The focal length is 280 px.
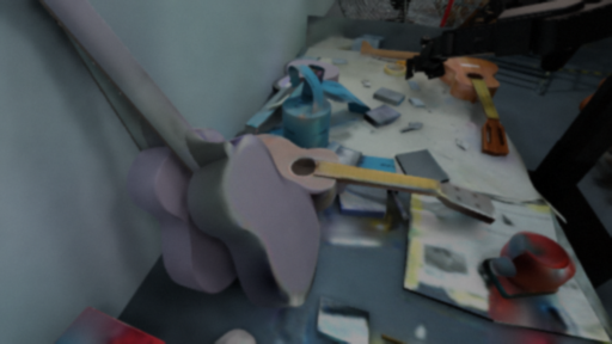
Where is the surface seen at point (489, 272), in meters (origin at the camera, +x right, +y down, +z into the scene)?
(0.349, 0.192, 0.542)

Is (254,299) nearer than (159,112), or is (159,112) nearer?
(159,112)

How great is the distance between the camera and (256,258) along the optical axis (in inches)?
15.89

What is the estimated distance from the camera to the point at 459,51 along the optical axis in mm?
840

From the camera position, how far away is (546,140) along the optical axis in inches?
89.35

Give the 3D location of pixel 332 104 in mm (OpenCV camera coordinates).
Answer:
(98, -245, 1033)

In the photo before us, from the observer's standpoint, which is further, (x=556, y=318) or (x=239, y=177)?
(x=556, y=318)

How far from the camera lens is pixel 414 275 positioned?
54.2 cm

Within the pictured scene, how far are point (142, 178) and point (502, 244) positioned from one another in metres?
0.68

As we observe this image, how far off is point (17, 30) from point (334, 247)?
55.2cm

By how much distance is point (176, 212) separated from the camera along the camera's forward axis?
38.9cm

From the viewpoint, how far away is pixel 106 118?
399 millimetres

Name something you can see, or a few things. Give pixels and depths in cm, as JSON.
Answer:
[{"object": "blue sandpaper roll", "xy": [304, 114], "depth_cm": 73.3}, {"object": "white block", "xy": [355, 324], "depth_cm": 47.1}, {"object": "sanding block", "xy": [373, 117], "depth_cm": 92.9}, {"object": "red sander", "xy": [546, 271], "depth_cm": 45.7}, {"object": "brown wooden ukulele", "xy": [482, 84], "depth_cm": 102.5}, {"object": "pale purple ukulele", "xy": [263, 247], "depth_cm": 39.6}]

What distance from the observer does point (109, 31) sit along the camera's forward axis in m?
0.30

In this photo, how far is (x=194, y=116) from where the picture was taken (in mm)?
610

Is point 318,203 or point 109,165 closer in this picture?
point 109,165

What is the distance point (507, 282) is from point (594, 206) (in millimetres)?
1881

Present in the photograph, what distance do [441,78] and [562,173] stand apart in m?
0.64
